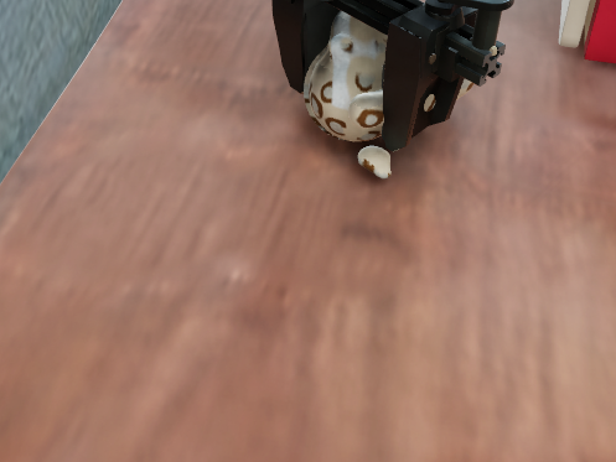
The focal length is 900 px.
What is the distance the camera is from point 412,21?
261 mm

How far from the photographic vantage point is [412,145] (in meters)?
0.316

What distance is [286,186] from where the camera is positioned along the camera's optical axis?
299 mm

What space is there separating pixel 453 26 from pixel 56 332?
0.143m

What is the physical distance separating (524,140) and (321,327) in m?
0.113

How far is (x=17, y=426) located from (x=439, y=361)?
11.2cm

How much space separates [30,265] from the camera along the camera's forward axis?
27.2cm

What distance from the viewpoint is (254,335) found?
0.832 ft

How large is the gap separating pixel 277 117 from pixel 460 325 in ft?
0.365

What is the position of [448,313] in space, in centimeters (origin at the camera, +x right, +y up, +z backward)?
(4.0, -2.4, -26.0)

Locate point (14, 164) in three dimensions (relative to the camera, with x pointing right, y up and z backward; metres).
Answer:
(-0.098, 0.022, -0.306)

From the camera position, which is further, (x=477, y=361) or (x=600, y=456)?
(x=477, y=361)

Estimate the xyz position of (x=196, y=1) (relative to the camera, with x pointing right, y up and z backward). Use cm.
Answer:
(-4.7, 9.7, -38.3)

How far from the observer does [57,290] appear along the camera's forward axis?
0.869 feet

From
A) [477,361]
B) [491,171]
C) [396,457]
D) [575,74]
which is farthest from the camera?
[575,74]

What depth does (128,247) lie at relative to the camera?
27.8cm

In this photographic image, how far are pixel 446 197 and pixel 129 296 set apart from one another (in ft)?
0.351

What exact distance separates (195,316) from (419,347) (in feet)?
0.210

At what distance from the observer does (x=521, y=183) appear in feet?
0.990

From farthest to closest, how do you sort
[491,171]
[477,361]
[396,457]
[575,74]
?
[575,74]
[491,171]
[477,361]
[396,457]

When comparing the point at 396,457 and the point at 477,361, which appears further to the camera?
the point at 477,361

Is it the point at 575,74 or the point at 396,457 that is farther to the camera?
the point at 575,74

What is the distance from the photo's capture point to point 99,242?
279 mm
